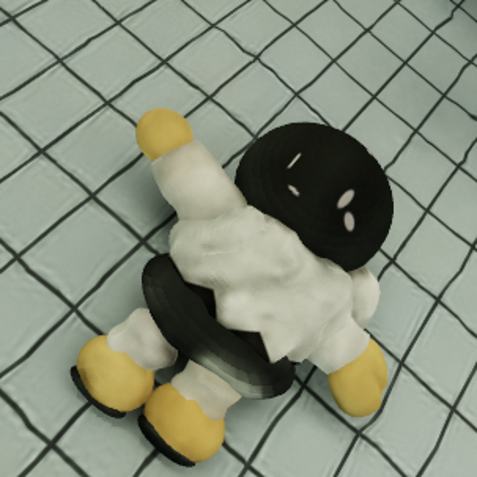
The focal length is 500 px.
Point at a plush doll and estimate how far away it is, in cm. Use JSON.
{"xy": [288, 282], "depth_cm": 20.1}
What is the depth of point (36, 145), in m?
0.265
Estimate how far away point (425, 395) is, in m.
0.274
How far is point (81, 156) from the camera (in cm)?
26.9
